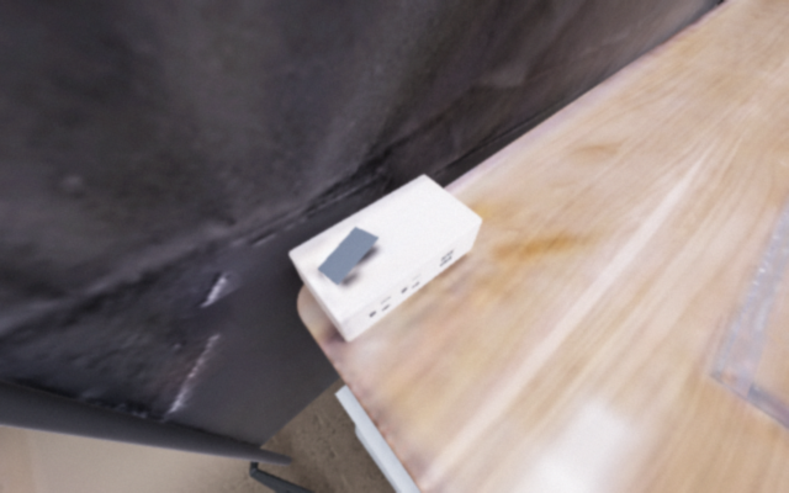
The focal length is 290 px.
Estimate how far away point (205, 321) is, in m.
0.264
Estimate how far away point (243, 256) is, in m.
0.244
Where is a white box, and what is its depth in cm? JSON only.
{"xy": [391, 264], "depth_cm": 20.9}
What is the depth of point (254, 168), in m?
0.197
